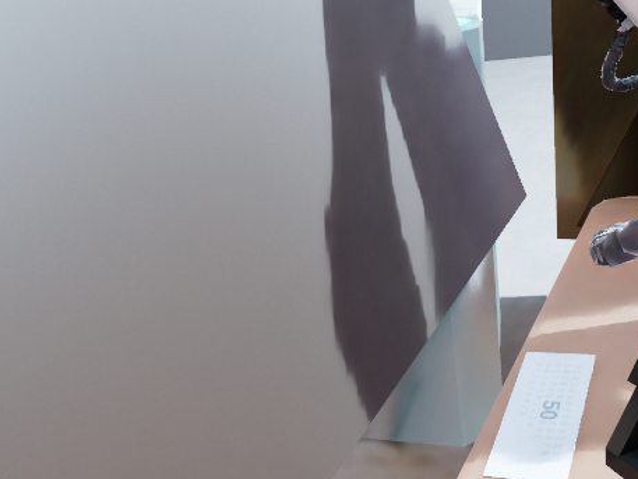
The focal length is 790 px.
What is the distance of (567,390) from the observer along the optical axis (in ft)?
1.571

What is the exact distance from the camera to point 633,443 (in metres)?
0.297

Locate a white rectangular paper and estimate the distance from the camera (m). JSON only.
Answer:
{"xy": [547, 430], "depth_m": 0.446}

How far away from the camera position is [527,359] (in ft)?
1.694

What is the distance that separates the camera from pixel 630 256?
0.730 feet

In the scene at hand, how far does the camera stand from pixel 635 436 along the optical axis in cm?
29.6

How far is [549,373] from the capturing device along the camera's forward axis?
0.498m

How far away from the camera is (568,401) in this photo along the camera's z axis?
0.468m
